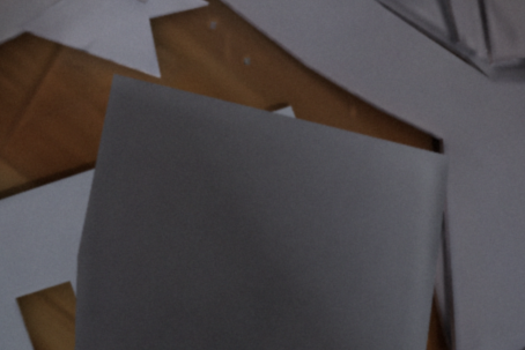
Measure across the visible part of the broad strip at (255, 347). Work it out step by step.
Physical span ≈ 5.3 cm
Opposite edges: (74, 347), (426, 347)
Apparent span = 426 - 74 = 352 px
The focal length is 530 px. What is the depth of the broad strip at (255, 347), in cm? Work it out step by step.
Depth = focal length * physical span / apparent span = 530 * 5.3 / 352 = 8.0 cm
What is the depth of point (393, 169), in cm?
7.8
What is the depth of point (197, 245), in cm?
7.9
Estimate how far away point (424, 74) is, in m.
0.273
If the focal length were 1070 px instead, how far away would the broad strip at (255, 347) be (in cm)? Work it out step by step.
Depth = focal length * physical span / apparent span = 1070 * 5.3 / 352 = 16.1 cm
